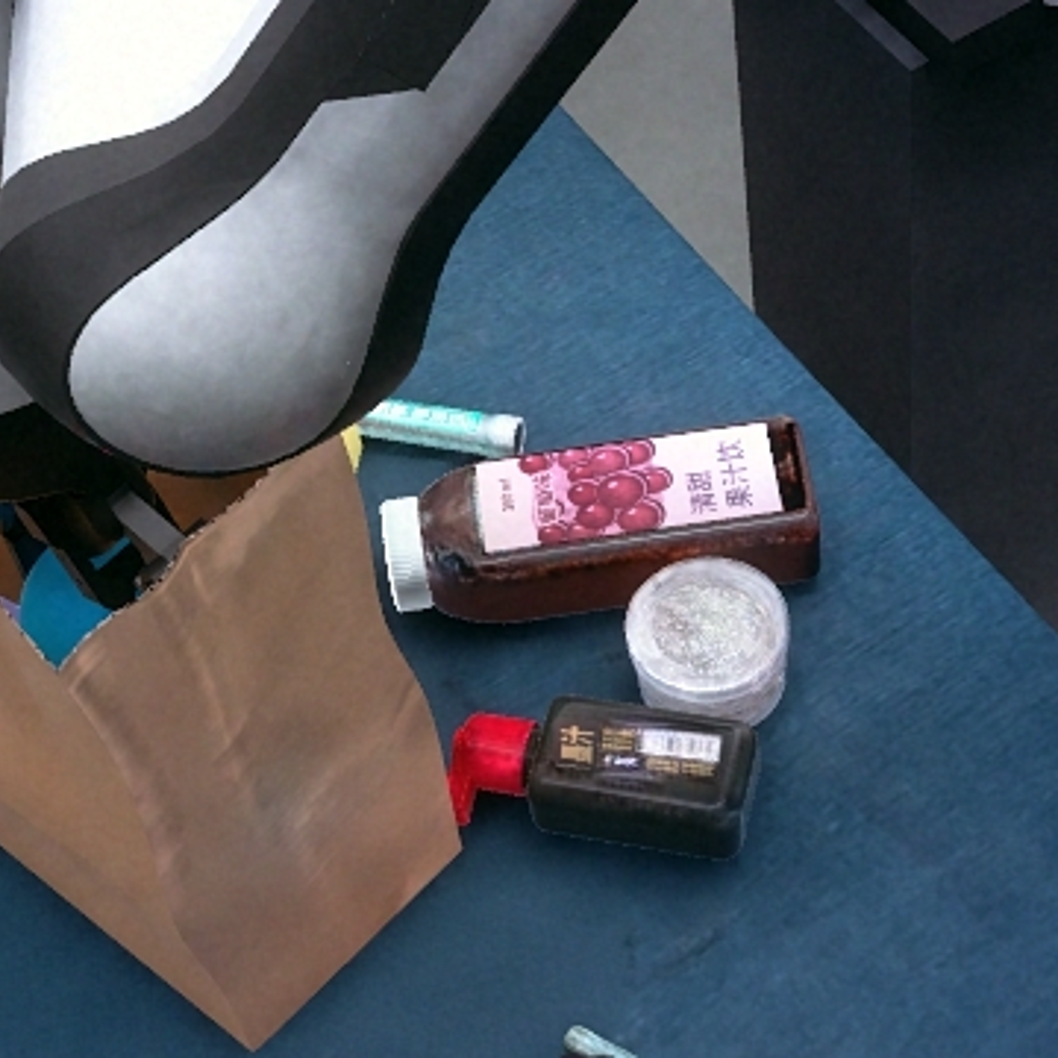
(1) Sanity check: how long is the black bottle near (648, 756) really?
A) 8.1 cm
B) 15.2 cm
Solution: A
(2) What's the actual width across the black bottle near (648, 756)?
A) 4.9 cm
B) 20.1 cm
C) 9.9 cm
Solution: A
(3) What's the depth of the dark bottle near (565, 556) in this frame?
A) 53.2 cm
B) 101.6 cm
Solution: B
